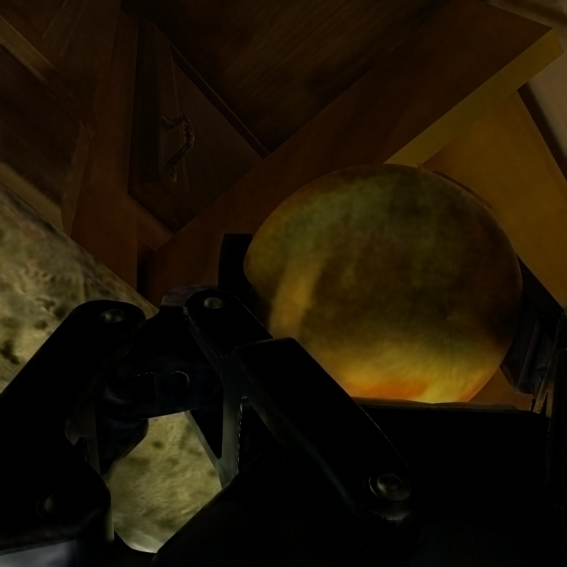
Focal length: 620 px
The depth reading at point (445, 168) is 0.384 m.
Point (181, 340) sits 0.119 m from the camera.
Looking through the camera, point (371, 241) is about 0.124 m away.
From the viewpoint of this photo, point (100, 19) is 0.581 m away.
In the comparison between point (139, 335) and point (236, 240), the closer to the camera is point (139, 335).
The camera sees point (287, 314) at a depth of 0.127 m.
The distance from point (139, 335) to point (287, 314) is 0.031 m.
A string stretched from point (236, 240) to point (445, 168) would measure 0.261 m.
